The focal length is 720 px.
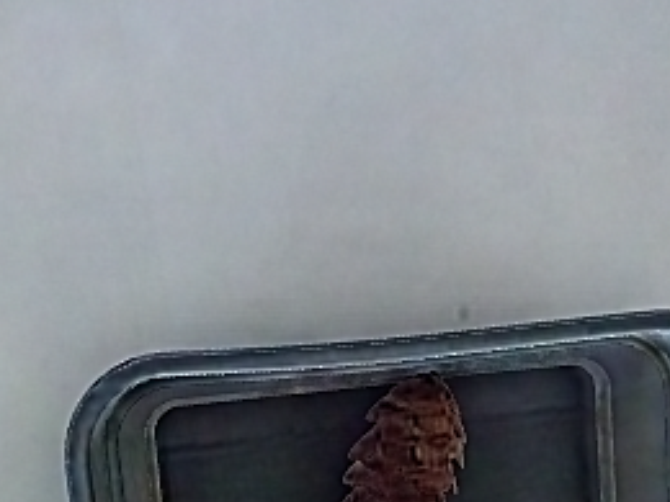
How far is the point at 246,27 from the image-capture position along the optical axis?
9.51 inches

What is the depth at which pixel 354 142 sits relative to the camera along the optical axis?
0.796 ft

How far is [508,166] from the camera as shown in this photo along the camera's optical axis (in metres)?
0.250

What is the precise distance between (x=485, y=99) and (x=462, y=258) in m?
0.052

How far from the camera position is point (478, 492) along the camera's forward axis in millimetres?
232

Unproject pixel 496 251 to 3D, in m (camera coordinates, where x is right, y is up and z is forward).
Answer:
(0.054, -0.001, 0.246)

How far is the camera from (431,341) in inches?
6.81

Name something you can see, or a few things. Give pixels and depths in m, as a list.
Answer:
- pine cone (408,446): 0.198 m

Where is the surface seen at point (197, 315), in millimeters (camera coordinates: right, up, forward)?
(-43, -21, 227)

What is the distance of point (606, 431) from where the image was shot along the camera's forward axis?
0.738 ft

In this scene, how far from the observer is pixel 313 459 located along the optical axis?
22.5cm

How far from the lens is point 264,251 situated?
0.233 metres
